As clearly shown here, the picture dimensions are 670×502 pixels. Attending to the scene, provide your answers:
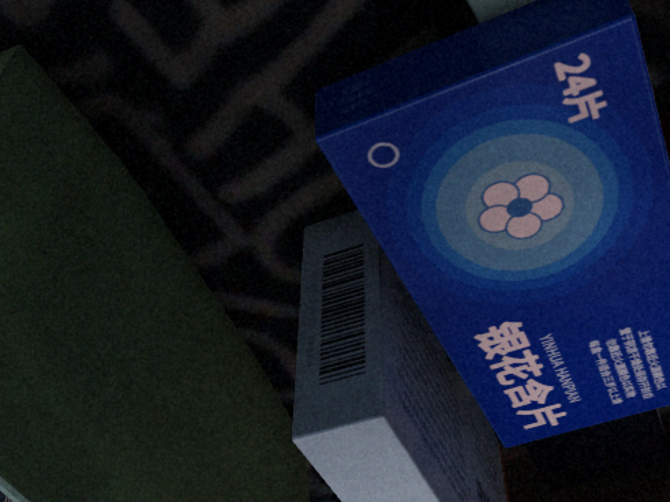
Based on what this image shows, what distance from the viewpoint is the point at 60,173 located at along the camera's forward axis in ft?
0.58

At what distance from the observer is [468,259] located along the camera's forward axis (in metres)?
0.17

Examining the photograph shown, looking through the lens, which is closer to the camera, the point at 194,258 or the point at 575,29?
the point at 575,29

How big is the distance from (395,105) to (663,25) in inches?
2.74

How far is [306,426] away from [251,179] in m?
0.07

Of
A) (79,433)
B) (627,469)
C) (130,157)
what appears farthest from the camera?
(627,469)

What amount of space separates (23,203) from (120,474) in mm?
54

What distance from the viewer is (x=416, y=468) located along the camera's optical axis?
0.569 feet

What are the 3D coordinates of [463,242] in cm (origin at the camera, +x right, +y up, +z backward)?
(2.5, 0.2, -16.7)

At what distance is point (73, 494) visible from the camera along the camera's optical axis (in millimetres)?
150

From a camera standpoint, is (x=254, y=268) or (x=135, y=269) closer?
(x=135, y=269)

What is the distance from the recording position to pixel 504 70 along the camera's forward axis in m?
0.14

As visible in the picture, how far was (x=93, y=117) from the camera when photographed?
0.640 feet

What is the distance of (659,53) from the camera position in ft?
0.60

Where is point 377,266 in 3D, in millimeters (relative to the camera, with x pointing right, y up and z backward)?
(10, -4, -192)

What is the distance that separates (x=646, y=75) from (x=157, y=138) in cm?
10.7

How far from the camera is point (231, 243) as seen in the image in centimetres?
22.0

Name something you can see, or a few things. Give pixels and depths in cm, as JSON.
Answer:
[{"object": "blue medicine carton", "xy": [491, 246], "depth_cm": 16.7}]
